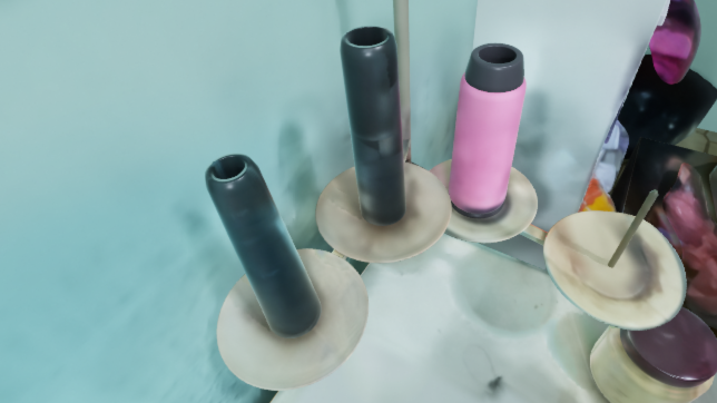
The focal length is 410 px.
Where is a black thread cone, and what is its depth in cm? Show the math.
Pixel: (386, 161)
Opposite edges: (349, 127), (401, 124)
Apparent size = √((401 - 349)² + (127 - 124)²) = 52 px
Physical size ≈ 3.9 cm
Distance from the camera = focal length × physical size / apparent size = 410 × 3.9 / 52 = 30.8 cm
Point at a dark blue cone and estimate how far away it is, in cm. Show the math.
Pixel: (274, 254)
Opposite edges: (237, 257), (288, 233)
Apparent size = √((288 - 237)² + (257 - 233)²) = 56 px
Physical size ≈ 3.5 cm
Distance from the camera = focal length × physical size / apparent size = 410 × 3.5 / 56 = 25.6 cm
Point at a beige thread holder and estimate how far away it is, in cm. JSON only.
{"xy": [591, 262], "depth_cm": 39.4}
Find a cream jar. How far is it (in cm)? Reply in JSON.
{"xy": [609, 346], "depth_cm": 41.1}
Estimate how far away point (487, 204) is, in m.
0.41
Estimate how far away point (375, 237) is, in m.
0.36
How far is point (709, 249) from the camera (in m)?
0.95
